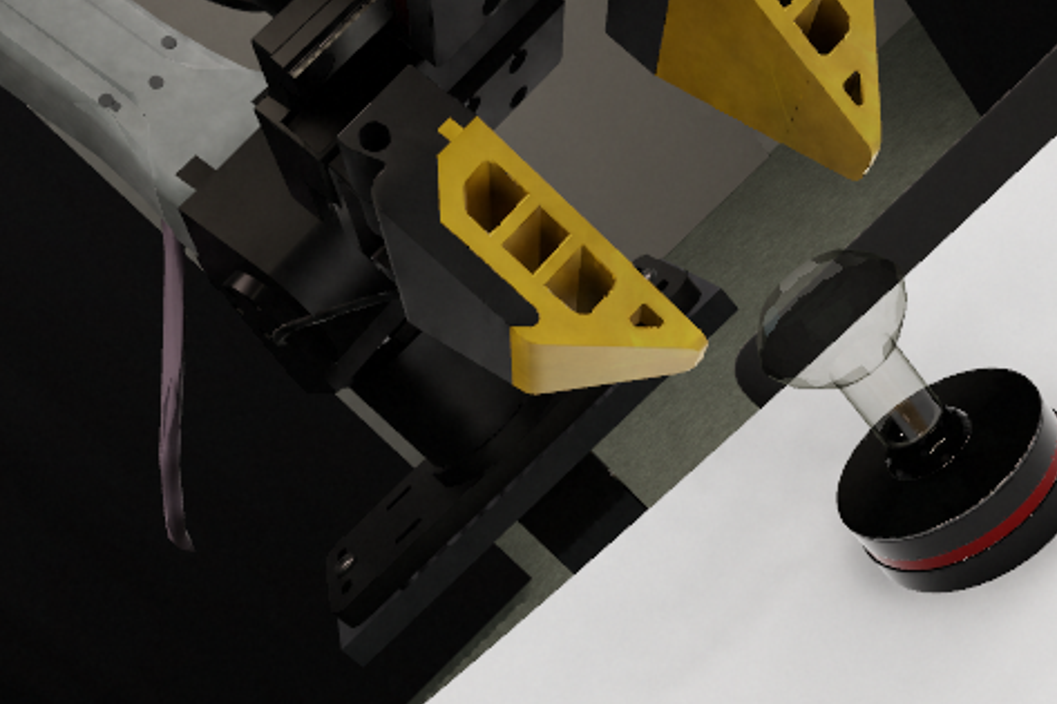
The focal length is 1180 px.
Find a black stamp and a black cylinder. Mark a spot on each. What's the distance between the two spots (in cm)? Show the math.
Black stamp: pixel (917, 452), depth ≈ 25.9 cm
Black cylinder: pixel (1033, 526), depth ≈ 24.9 cm
Difference across the image ≈ 2.7 cm
Depth difference = 25.9 − 24.9 = 1.0 cm
Distance = √(difference across the image² + depth difference²) = √(2.7² + 1.0²) = 2.9 cm
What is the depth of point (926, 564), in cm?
25.7
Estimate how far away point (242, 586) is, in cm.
187.2
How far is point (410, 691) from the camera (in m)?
2.016
